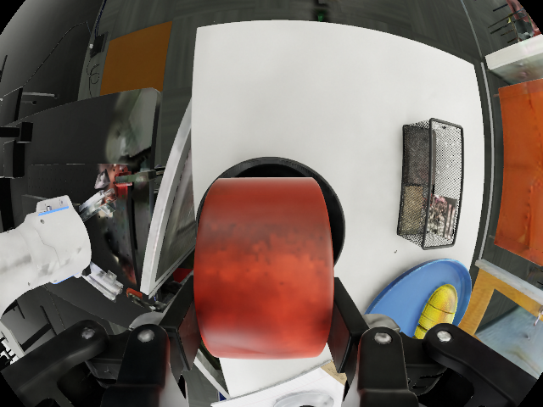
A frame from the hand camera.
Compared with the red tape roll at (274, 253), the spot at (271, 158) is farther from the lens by 9.3 cm.
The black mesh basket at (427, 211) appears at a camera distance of 19.8 cm.
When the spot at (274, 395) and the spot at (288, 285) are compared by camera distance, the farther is the spot at (274, 395).
